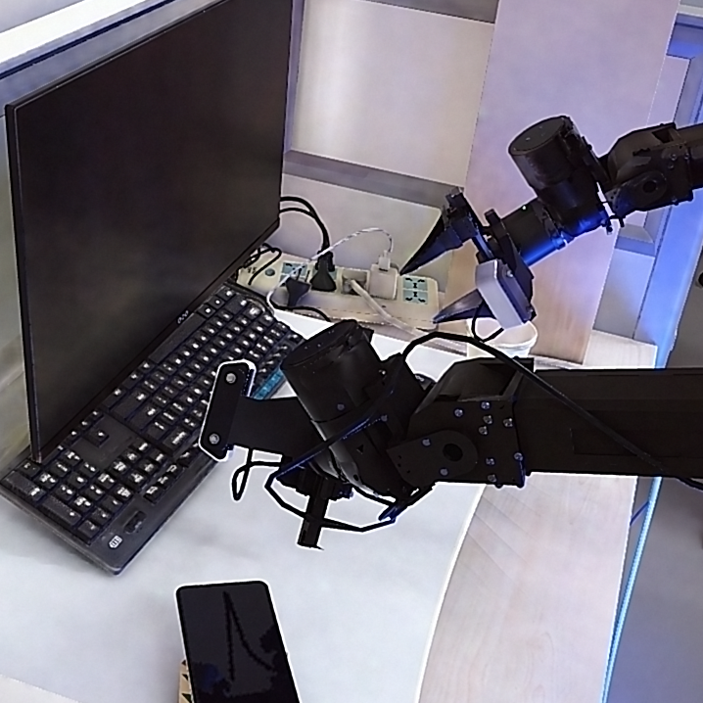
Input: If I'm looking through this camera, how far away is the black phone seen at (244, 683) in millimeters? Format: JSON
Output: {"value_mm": 755}
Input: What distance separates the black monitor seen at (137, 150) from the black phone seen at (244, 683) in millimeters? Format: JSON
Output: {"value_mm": 467}
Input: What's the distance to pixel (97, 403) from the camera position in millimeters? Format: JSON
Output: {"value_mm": 1004}
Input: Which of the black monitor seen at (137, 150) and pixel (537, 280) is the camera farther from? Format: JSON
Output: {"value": "pixel (537, 280)"}
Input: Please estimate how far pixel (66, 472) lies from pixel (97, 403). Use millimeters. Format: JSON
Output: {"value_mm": 72}
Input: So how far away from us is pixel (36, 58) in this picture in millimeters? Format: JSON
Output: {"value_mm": 939}
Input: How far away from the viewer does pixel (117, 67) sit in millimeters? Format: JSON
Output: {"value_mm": 888}
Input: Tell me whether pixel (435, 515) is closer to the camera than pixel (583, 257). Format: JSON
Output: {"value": true}
